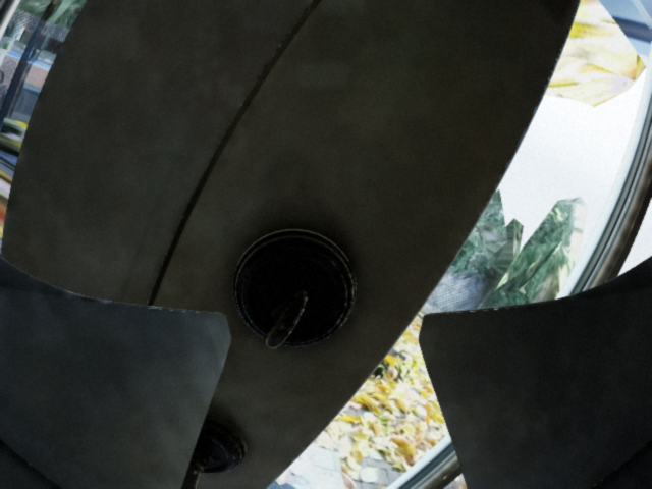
What's the depth to the surface at column 480, row 46?
A: 13.4 centimetres B: 1.7 centimetres C: 3.4 centimetres D: 6.7 centimetres
Answer: A
Along the approach direction, how far is the surface at column 162, row 31 past the fingertips?
A: 4.0 centimetres B: 0.9 centimetres C: 1.9 centimetres D: 8.6 centimetres
Answer: D
sideways move needed to align with the surface at column 162, row 31?
A: left 8.4 centimetres B: right 8.4 centimetres
Answer: A
fingertips to the surface at column 248, row 356, full move in tool frame pls
A: left 4.4 centimetres, then down 6.6 centimetres, then forward 4.4 centimetres B: left 4.4 centimetres, then up 6.6 centimetres, then forward 4.4 centimetres C: right 4.4 centimetres, then up 6.6 centimetres, then forward 4.4 centimetres D: right 4.4 centimetres, then down 6.6 centimetres, then forward 4.4 centimetres
Answer: A
Which way is the surface at column 480, row 46 from the fingertips, left or right, and how far?
A: right 8.4 centimetres B: left 8.4 centimetres
Answer: A
